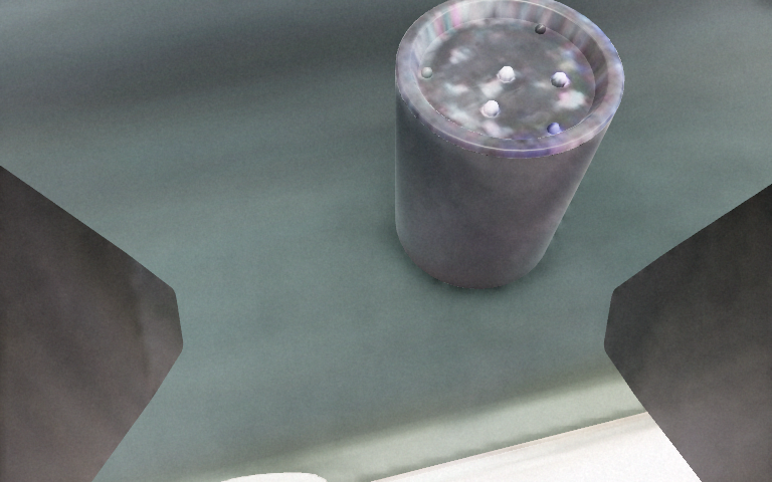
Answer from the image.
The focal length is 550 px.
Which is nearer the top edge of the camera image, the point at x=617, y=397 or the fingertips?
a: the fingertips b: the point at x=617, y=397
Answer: a
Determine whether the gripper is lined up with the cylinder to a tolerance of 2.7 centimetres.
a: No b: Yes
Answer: a
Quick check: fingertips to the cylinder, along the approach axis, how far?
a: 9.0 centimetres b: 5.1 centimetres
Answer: a
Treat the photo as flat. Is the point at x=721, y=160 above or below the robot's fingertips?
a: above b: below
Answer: a
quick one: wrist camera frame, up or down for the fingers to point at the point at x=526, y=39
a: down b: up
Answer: b
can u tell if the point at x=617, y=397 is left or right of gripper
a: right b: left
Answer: a
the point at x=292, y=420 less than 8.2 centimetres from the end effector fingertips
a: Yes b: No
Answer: b
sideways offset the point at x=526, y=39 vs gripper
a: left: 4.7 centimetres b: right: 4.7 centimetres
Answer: b
